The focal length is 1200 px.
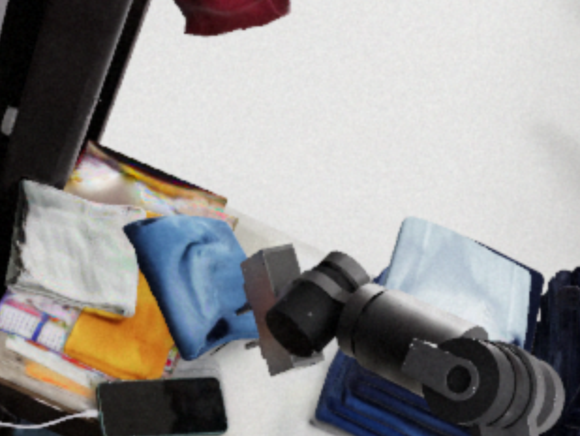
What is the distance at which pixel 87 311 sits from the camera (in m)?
1.530

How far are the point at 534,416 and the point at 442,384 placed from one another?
9.5cm

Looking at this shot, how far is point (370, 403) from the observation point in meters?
1.540

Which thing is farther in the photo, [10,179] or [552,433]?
[10,179]

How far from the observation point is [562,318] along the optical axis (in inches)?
59.66

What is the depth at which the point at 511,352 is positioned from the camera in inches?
41.32

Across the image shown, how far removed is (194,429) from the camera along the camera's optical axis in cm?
149.6

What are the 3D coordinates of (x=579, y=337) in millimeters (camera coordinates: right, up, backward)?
(357, -148, -1484)

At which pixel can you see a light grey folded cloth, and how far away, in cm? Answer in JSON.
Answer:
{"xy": [77, 237], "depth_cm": 158.2}

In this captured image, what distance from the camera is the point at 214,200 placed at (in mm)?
1727

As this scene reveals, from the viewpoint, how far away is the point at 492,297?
5.079 feet

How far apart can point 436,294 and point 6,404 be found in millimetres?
560

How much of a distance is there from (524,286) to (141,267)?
0.506 m

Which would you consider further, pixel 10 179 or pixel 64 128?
pixel 10 179

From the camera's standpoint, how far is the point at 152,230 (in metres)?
1.585

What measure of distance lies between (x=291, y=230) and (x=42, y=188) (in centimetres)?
180.2

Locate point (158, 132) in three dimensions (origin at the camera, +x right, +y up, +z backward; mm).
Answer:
(-373, 241, -3403)
